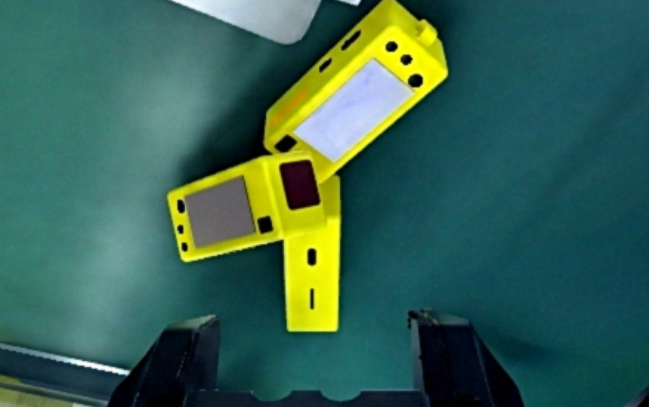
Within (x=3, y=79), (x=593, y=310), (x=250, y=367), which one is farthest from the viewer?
(x=250, y=367)

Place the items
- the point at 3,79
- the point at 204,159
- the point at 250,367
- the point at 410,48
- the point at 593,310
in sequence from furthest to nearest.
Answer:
the point at 250,367 > the point at 593,310 > the point at 204,159 > the point at 3,79 > the point at 410,48

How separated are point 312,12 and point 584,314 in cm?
21.9

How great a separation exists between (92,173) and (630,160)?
0.648 ft

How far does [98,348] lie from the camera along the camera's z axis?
0.362m

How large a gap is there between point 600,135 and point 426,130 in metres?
0.063

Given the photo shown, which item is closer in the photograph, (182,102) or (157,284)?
(182,102)

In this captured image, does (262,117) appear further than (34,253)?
No

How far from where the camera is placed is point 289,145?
0.863ft

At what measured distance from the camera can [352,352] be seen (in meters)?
0.365

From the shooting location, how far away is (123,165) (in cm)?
29.4

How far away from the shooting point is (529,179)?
11.77 inches

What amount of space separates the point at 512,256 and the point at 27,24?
200mm

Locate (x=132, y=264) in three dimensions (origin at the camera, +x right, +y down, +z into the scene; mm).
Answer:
(-78, 25, 328)

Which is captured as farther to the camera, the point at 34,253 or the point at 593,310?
the point at 593,310

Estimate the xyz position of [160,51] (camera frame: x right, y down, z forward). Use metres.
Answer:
(-0.054, -0.050, 0.264)

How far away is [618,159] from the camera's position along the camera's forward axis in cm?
29.3

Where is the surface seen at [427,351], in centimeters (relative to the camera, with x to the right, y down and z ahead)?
(2.0, 2.9, 15.7)

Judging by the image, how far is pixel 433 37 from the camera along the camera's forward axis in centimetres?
24.3

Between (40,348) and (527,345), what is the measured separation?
218 millimetres

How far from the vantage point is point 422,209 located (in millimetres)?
309

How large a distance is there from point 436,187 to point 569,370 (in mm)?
132

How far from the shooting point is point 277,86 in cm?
27.2
